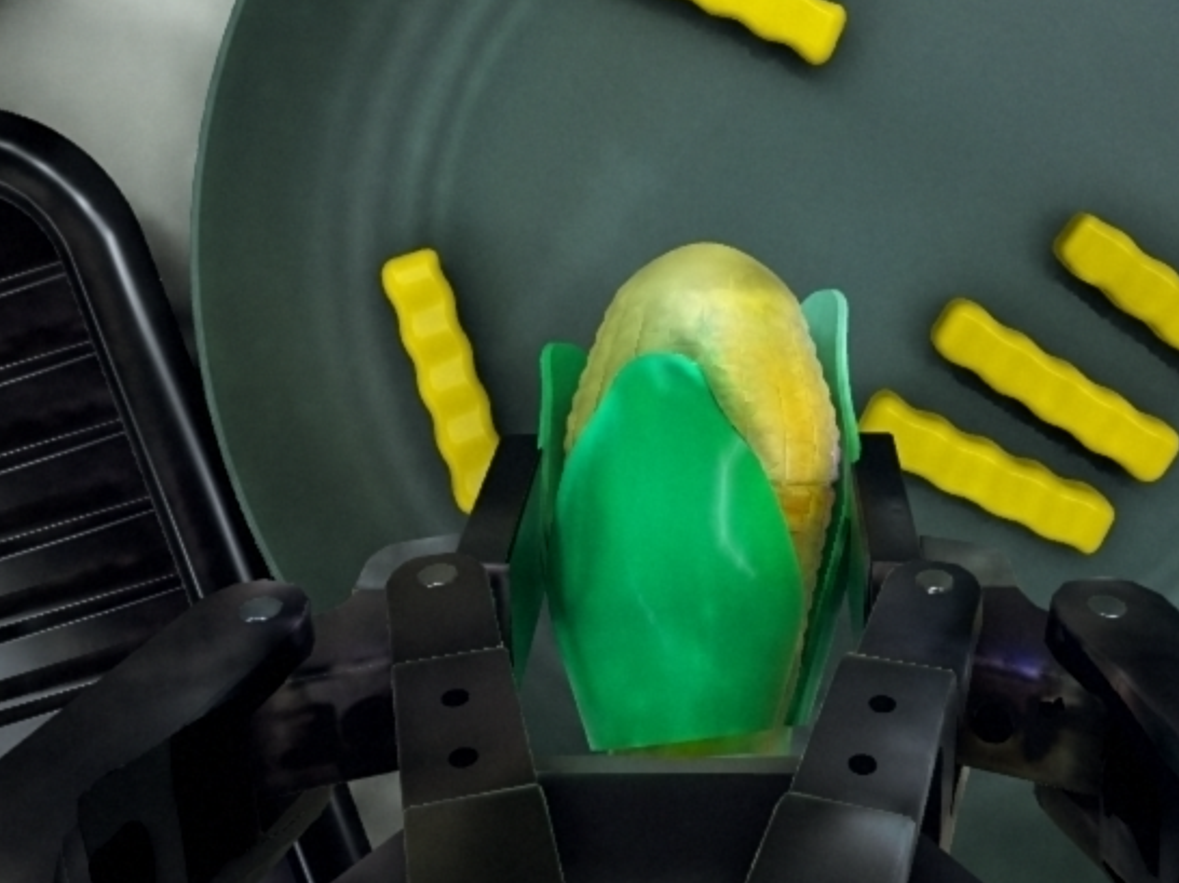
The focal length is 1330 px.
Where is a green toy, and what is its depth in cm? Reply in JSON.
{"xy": [646, 530], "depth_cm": 17.1}
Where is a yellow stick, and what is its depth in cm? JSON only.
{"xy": [806, 35], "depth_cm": 25.0}
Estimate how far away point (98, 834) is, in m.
0.12
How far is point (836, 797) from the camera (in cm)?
11.5
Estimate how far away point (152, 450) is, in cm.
25.1
